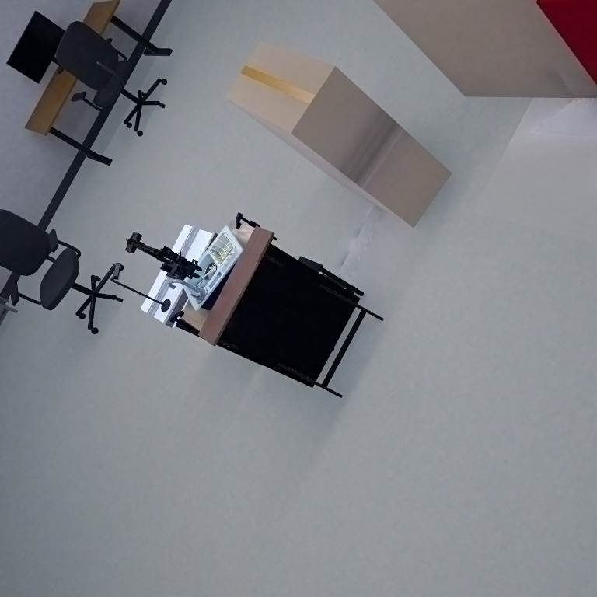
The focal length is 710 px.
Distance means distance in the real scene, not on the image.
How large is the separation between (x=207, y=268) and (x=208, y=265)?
0.019 m

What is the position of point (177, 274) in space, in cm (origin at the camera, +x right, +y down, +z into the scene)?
(-64.8, -13.1, 380.0)

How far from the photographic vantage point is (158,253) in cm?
347.2

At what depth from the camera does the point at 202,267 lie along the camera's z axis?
367.3cm

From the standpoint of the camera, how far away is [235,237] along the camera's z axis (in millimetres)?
3529

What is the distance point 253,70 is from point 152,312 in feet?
4.658

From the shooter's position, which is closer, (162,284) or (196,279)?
(196,279)

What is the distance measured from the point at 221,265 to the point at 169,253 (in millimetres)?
260

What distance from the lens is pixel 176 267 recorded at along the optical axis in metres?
3.767

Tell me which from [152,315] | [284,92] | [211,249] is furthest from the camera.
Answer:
[152,315]

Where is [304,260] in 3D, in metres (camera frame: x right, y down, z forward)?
(0.031, -0.208, 3.825)

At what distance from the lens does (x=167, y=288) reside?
3.971 metres

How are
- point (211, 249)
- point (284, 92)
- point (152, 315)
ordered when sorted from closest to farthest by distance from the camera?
point (284, 92)
point (211, 249)
point (152, 315)

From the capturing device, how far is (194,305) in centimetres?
353.2

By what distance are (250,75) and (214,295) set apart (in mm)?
1184

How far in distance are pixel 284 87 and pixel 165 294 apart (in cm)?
132.4

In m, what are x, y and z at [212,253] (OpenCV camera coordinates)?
(-0.439, -0.232, 3.618)

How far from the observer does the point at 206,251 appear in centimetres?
365.6

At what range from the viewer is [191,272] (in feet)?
11.541

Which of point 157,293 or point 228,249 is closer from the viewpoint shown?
point 228,249

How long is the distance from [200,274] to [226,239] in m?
0.233

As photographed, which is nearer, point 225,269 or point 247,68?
point 225,269

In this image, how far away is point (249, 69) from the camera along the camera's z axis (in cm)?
376.3
